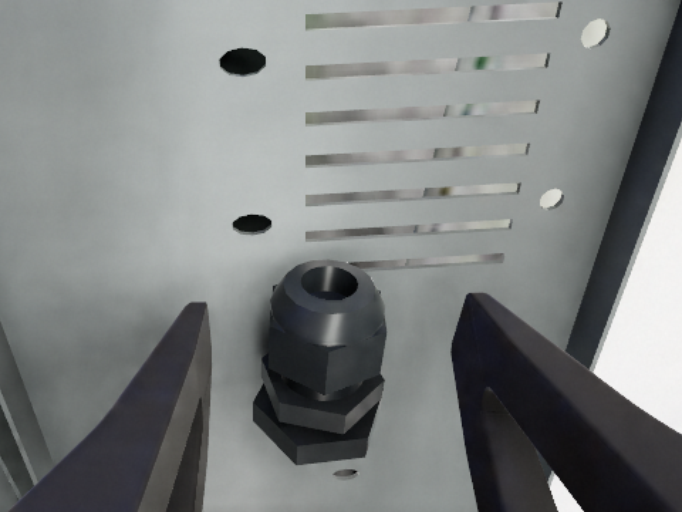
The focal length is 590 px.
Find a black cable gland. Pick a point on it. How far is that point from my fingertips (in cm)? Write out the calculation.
Where the fingertips would meet: pixel (332, 325), depth ≈ 9.8 cm
Black cable gland: pixel (341, 410), depth ≈ 9.4 cm
Forward = object depth - fingertip depth = 9.4 - 9.8 = -0.4 cm
Right of the fingertips ≈ 0.1 cm
Down from the fingertips ≈ 1.3 cm
Distance = √(forward² + right² + down²) = √((-0.4)² + 0.1² + 1.3²) = 1.4 cm
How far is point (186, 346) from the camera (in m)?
0.08
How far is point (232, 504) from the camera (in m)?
0.14
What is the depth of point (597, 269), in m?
0.11
